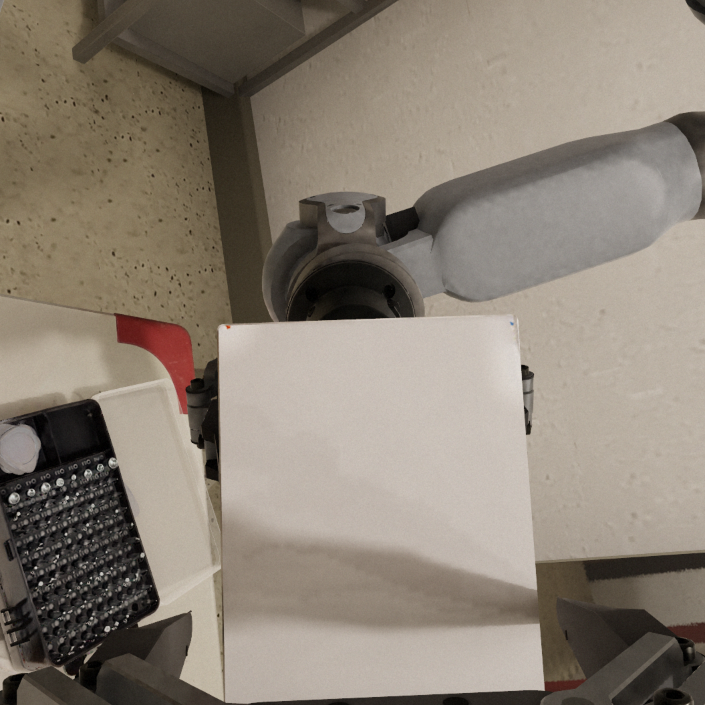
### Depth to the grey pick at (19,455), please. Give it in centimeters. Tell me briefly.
Somewhere near 49.4 centimetres.

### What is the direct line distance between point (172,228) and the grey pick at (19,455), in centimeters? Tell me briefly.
About 135.5 centimetres, straight-line.

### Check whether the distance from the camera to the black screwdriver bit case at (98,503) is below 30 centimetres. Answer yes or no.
No

